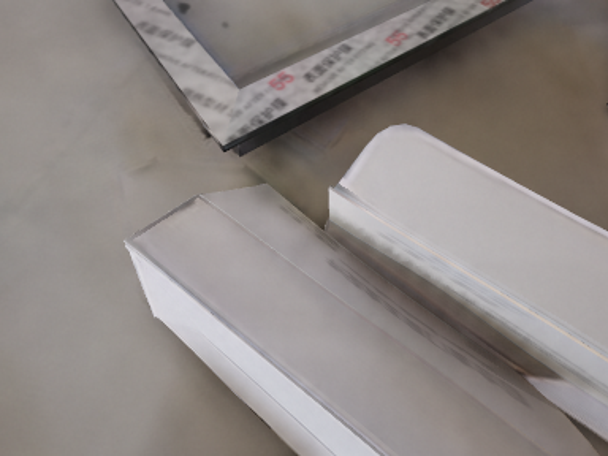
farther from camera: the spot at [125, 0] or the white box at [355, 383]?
The spot at [125, 0].

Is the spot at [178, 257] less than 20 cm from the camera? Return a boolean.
True

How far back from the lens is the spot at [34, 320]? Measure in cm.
16.7 cm.

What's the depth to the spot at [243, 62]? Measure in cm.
29.1 cm.

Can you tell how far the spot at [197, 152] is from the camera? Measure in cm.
23.8 cm.

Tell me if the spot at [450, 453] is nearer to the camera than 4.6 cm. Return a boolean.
False

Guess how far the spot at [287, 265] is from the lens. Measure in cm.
12.0 cm.

